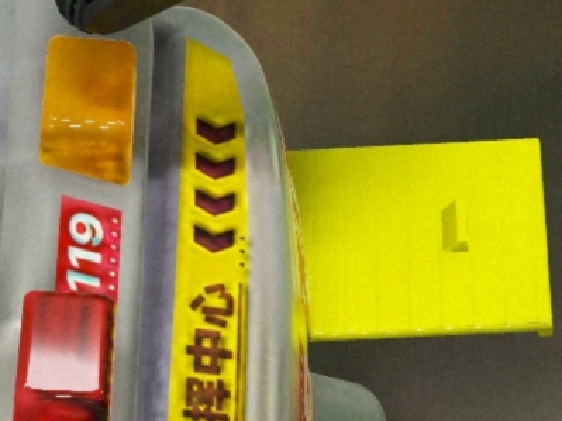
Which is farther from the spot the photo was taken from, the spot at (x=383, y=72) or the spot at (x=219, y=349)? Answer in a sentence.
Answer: The farther one is the spot at (x=383, y=72).
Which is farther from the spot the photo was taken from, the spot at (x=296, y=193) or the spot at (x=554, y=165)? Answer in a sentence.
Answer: The farther one is the spot at (x=554, y=165).
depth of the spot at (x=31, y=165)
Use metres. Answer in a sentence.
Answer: I'd say 0.641m.
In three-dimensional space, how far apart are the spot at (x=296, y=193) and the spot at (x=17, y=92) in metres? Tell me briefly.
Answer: Roughly 0.067m.
